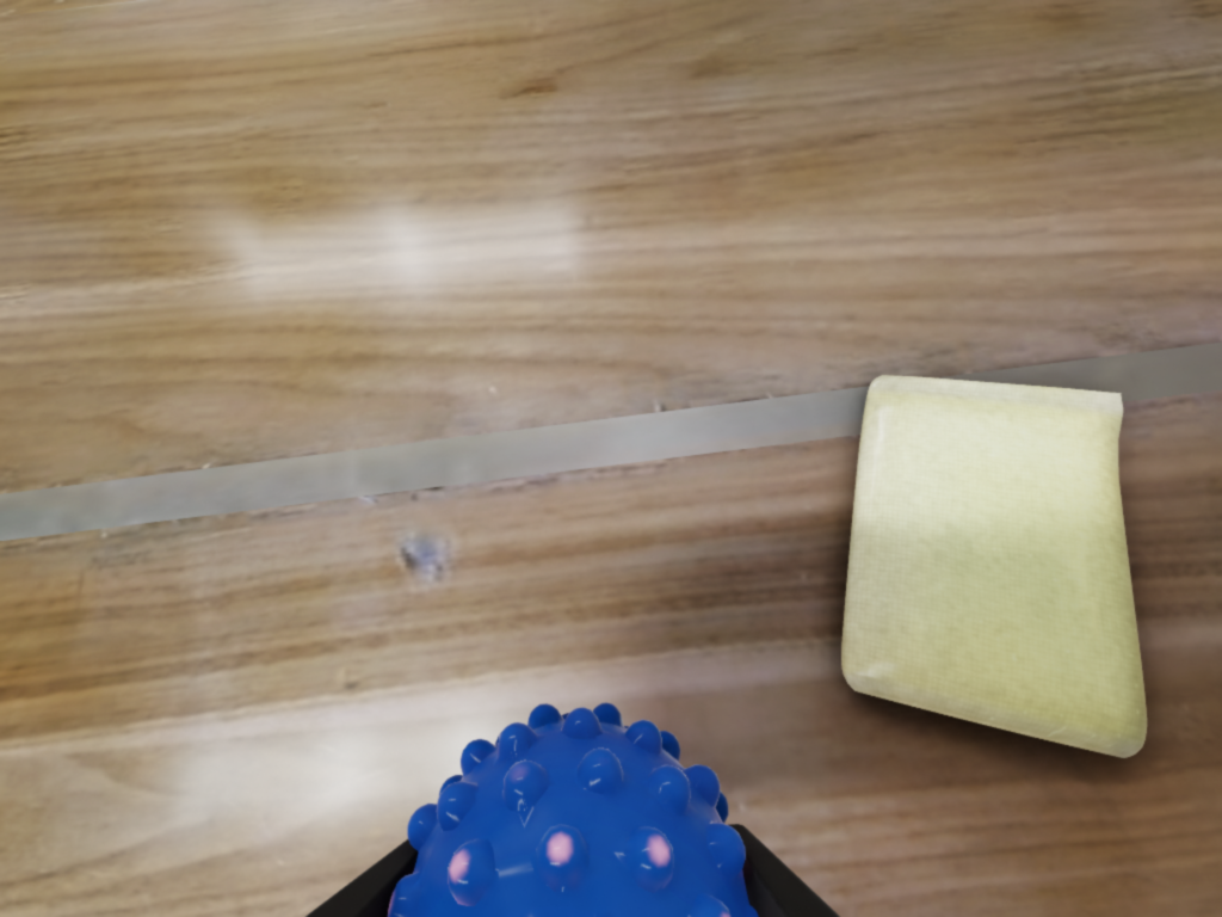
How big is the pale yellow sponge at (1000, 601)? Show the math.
Actual size ~ 10.7 cm
Edges: (991, 725), (1017, 384)
Apparent size = sqrt((1017 - 991)**2 + (725 - 384)**2) = 342 px
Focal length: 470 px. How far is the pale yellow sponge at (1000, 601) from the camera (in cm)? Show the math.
Depth = focal length * actual size / apparent size = 470 * 10.7 / 342 = 14.7 cm
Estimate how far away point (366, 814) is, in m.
0.147
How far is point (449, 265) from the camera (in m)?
0.195
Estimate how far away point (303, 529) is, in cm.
17.0
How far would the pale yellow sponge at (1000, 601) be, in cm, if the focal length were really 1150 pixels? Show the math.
Depth = focal length * actual size / apparent size = 1150 * 10.7 / 342 = 36.0 cm
